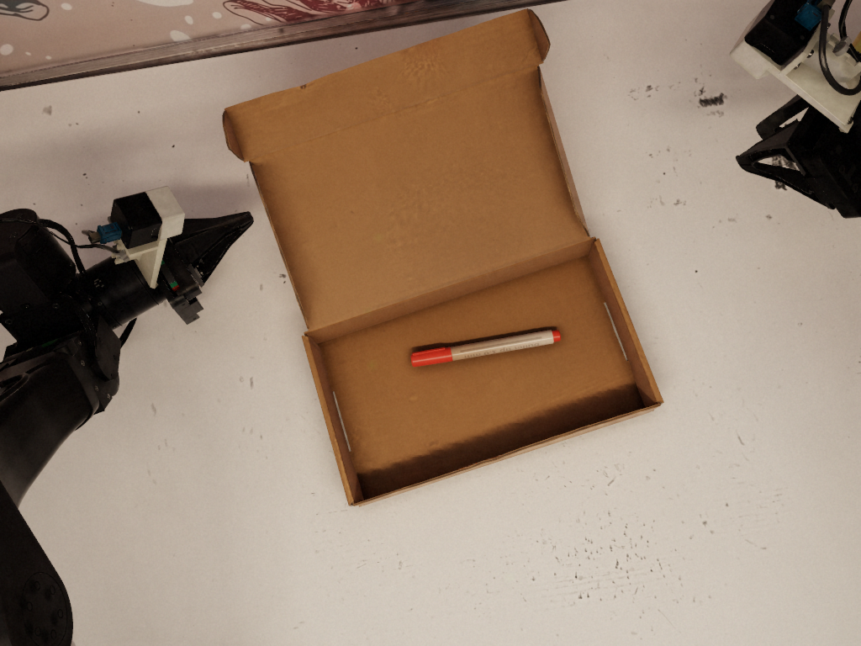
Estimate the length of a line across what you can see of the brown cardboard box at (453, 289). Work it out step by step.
Actual size ≈ 37.4 cm
Opposite edges: (376, 58), (509, 457)
Size in pixels = √((509 - 376)² + (457 - 58)²) = 421 px
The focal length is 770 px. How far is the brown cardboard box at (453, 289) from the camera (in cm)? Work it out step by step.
Depth = focal length · actual size / size in pixels = 770 · 37.4 / 421 = 68.4 cm
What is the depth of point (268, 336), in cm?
74.9
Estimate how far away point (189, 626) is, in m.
0.692
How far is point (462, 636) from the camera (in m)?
0.670
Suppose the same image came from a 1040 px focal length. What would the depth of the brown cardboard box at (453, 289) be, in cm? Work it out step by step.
Depth = focal length · actual size / size in pixels = 1040 · 37.4 / 421 = 92.4 cm
